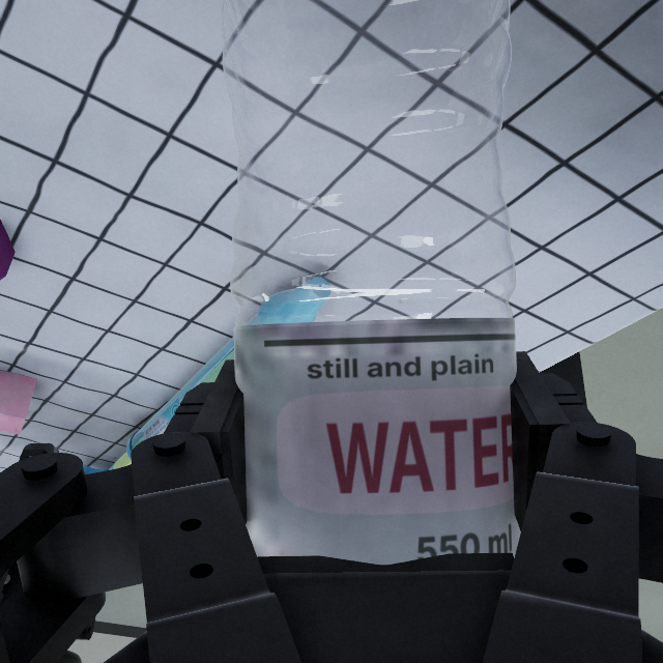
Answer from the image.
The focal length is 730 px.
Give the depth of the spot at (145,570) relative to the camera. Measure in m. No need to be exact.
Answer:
0.08 meters
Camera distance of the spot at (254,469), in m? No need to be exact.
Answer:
0.13 meters
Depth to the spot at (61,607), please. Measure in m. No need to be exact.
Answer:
0.11 meters
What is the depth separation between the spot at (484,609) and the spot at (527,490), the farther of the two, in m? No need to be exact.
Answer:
0.04 meters
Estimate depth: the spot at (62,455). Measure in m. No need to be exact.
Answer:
0.11 meters
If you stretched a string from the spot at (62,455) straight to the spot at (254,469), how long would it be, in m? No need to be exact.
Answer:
0.03 meters
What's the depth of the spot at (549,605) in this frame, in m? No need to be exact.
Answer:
0.07 meters
